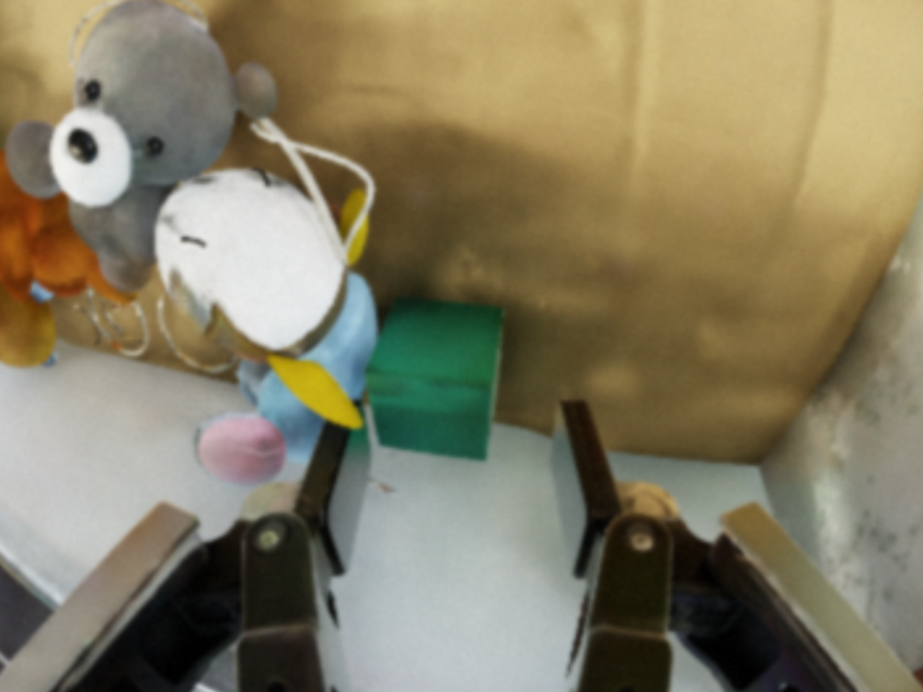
In the left-right direction, point (603, 248) is displaced from the claw by 3.2 cm to the right.
I need to move sideways to line up with point (222, 19), and the move is 5.4 cm to the left.
Point (222, 19) lies at roughly 8.5 cm from the camera.
